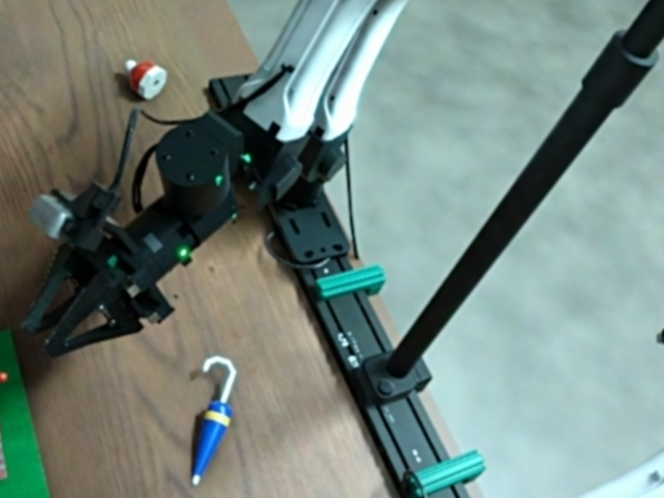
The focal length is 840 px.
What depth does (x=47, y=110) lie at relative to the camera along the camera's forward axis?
100.8 cm

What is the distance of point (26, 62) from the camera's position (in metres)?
1.04

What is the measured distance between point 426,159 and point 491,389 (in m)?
0.64

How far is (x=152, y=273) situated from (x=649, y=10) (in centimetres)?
44.1

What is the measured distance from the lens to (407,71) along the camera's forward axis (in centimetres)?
232.7

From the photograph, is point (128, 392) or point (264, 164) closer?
point (264, 164)

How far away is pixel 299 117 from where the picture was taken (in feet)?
2.44

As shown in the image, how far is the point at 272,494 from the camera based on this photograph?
2.673 feet

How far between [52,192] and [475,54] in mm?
1954

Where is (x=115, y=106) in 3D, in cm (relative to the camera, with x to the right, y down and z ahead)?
(-26.9, -17.7, 103.8)

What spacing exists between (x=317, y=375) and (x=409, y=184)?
1246 mm

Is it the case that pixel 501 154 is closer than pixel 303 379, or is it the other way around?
pixel 303 379

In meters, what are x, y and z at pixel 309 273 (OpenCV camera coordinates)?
(-0.025, 0.028, 0.946)

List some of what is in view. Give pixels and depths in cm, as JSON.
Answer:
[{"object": "umbrella", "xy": [216, 430], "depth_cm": 81.4}, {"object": "bobble hat", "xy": [153, 80], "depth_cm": 103.5}]

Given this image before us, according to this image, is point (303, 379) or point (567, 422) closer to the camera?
point (303, 379)

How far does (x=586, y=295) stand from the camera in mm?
2028

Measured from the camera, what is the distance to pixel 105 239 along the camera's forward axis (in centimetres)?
71.3

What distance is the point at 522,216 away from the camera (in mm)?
648
